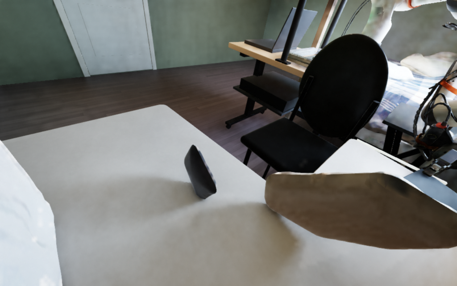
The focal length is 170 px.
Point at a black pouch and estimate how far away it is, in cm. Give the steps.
Position in the image: (201, 174)
Edges: (187, 151), (209, 195)
Span in the image = √((209 - 187)² + (195 - 151)²) = 49 px
Actual span ≈ 9.7 cm
Distance = focal length × actual span / span in the image = 170 × 9.7 / 49 = 33.7 cm
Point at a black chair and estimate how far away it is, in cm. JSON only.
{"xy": [352, 71], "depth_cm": 65.7}
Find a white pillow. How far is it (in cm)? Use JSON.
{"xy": [407, 76], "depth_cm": 133.4}
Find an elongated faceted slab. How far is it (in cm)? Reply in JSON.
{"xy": [340, 209], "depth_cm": 25.5}
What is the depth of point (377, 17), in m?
0.84
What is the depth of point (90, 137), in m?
0.46
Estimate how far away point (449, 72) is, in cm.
61.1
